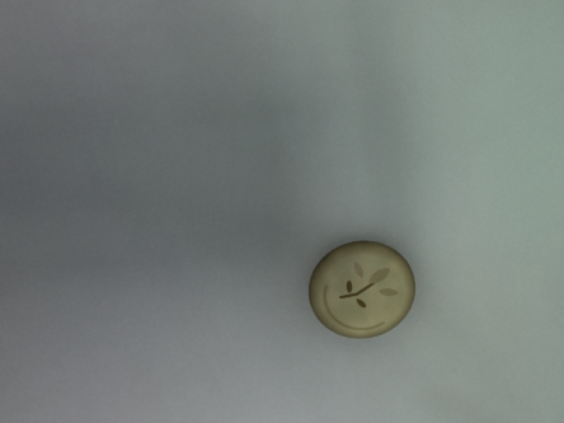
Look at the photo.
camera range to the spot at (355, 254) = 0.223 metres.
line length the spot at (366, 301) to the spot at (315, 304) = 0.012 metres.
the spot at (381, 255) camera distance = 0.223 metres.
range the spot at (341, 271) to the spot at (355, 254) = 0.005 metres.
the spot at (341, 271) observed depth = 0.224 metres.
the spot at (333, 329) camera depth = 0.230 metres.
